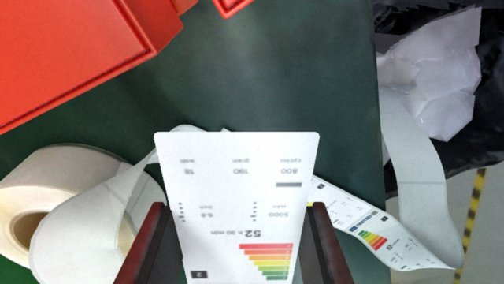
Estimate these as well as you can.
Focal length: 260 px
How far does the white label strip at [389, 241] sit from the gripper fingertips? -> 28.3 cm.
